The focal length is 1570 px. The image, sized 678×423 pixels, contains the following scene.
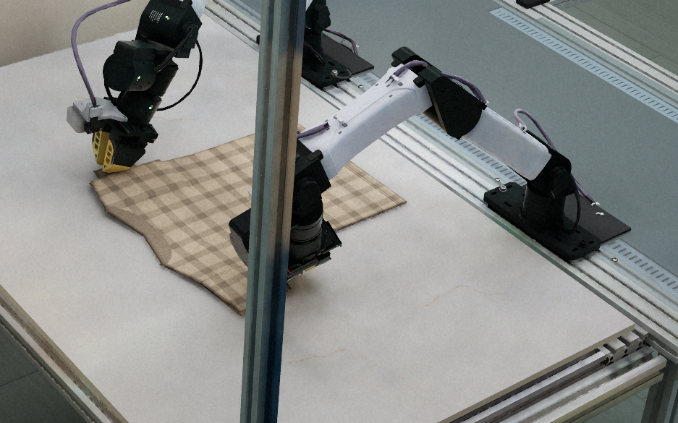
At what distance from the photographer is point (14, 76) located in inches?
106.40

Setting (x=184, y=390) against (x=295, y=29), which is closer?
(x=295, y=29)

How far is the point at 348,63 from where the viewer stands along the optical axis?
2820mm

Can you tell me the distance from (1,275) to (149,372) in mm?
300

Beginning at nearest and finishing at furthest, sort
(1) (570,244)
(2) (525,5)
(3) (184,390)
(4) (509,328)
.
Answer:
(3) (184,390)
(4) (509,328)
(1) (570,244)
(2) (525,5)

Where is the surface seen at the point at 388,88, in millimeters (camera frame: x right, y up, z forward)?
(67, 164, 2102)

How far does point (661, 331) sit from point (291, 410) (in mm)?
569

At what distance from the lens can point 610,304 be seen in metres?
2.315

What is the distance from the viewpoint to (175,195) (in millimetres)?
2425

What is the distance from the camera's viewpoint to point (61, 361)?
2124 mm

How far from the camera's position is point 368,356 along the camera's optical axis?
215.6 centimetres

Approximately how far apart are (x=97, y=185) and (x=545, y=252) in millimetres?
695

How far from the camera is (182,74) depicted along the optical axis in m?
2.751

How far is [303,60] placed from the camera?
109.68 inches

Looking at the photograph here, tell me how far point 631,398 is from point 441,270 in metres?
1.111

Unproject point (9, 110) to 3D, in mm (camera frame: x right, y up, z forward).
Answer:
(-549, 168, 2610)

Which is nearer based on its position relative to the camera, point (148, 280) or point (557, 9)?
point (148, 280)

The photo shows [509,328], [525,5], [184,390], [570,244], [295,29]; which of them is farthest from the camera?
[525,5]

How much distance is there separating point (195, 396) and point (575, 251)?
0.656 meters

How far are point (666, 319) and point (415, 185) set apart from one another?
0.467 m

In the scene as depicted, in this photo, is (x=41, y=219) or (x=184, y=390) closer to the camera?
(x=184, y=390)

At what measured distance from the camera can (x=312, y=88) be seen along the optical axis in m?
2.753

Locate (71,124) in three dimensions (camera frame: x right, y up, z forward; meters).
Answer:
(-0.405, 0.133, 2.384)
